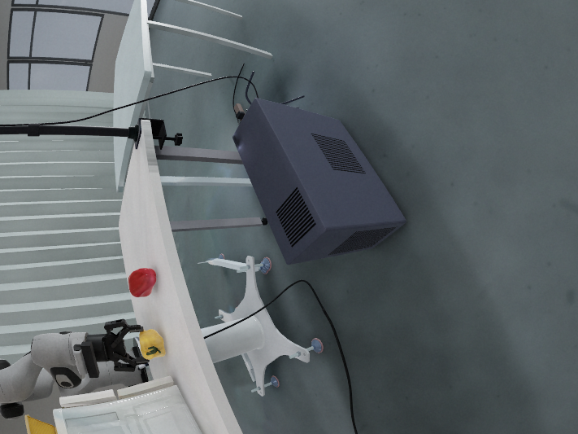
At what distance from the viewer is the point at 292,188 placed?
768 mm

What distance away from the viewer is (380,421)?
1024 mm

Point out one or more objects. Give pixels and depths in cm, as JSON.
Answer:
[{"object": "computer", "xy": [319, 202], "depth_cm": 73.0}, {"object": "red bell pepper", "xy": [146, 277], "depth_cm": 62.1}, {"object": "side table", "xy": [136, 69], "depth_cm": 90.0}, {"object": "yellow container", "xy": [45, 431], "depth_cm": 36.4}, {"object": "yellow bell pepper", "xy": [147, 341], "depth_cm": 63.0}]

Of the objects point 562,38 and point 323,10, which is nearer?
point 562,38

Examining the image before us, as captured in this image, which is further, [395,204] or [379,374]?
[379,374]

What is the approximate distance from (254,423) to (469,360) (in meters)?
1.711

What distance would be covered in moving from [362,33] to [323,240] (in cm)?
88.8

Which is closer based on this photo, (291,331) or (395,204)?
(395,204)

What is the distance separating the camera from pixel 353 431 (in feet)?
3.719

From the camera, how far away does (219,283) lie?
2037 mm

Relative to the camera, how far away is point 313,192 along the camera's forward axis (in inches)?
29.19

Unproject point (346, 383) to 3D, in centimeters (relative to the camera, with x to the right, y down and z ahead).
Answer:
(25.4, 73.9, 117.0)

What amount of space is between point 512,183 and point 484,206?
113 mm

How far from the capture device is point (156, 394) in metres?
0.573

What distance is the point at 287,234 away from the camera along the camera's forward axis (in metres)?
0.789

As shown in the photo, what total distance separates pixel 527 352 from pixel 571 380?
7.49 inches

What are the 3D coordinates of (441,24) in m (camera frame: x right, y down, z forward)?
(0.518, -0.661, 0.779)

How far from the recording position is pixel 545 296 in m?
0.593
